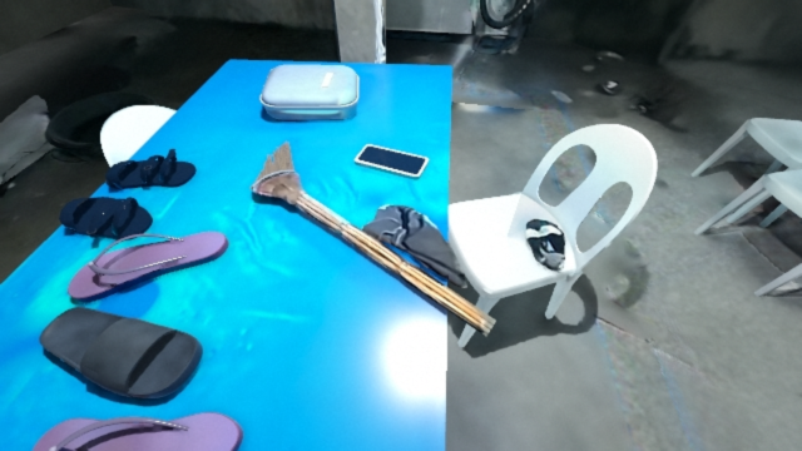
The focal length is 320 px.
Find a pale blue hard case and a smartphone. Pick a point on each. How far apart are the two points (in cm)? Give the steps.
Pale blue hard case: pixel (333, 95), depth ~ 89.7 cm
Smartphone: pixel (387, 158), depth ~ 82.2 cm
Gap in the image plane ~ 24.5 cm
Depth gap = 89.7 - 82.2 = 7.5 cm
Straight-line distance = sqrt(gap in the image plane**2 + depth gap**2) = sqrt(24.5**2 + 7.5**2) = 25.6 cm
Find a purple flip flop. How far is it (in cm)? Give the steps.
Location: (105, 283)
Edges: (136, 234), (151, 277)
Span in pixels = sqrt((151 - 136)**2 + (277 - 234)**2) = 46 px
True span ~ 8.8 cm
Depth = focal length * true span / span in pixels = 320 * 8.8 / 46 = 61.2 cm
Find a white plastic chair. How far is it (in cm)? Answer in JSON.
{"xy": [490, 238], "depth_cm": 112.9}
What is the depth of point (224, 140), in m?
0.869
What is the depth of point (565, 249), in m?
1.098
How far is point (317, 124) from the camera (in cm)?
93.0
